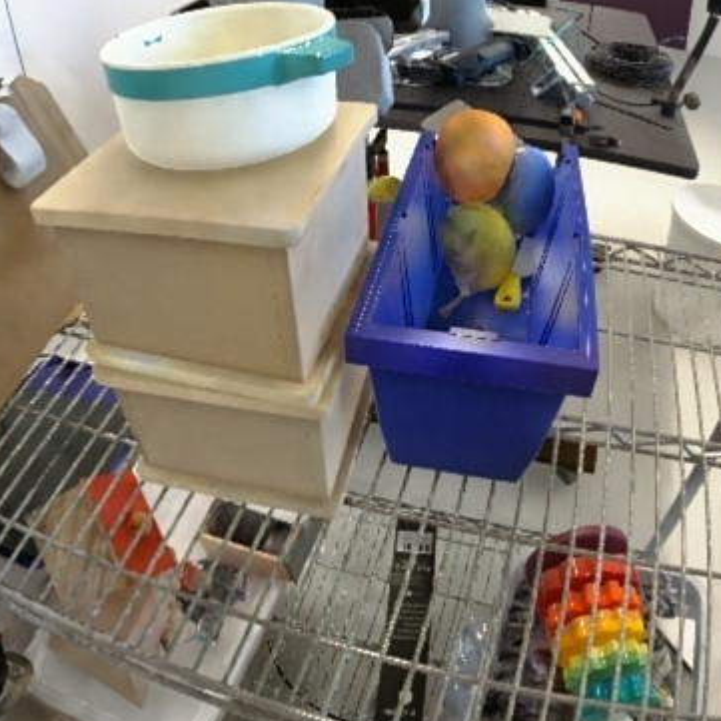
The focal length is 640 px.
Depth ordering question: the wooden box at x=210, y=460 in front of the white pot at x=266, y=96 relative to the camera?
No.
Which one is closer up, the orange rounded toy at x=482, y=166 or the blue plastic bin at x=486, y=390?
blue plastic bin
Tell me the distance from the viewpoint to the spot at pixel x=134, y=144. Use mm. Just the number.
301
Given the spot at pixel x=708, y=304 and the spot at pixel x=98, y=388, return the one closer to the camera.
spot at pixel x=98, y=388
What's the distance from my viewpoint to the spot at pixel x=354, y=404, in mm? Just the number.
459
